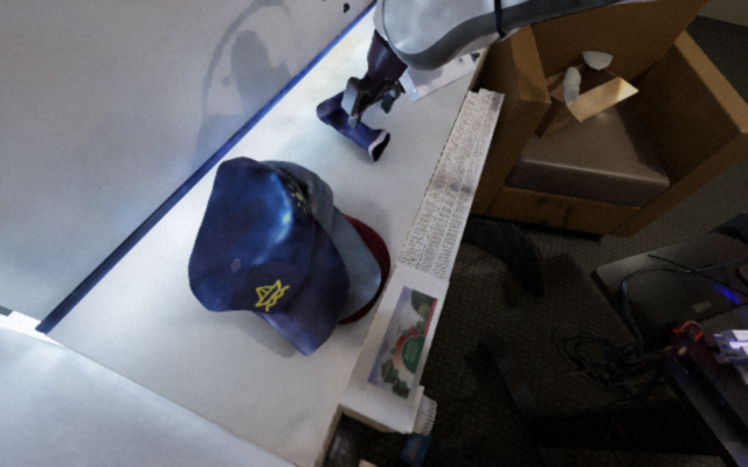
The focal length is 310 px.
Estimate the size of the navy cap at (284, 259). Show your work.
Physical size ≈ 20.7 cm
Edges: (202, 220), (350, 290)
Size in pixels = √((350 - 202)² + (290 - 220)²) = 164 px
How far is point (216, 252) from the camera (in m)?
0.371
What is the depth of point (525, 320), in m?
1.287
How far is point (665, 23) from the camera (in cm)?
117.0
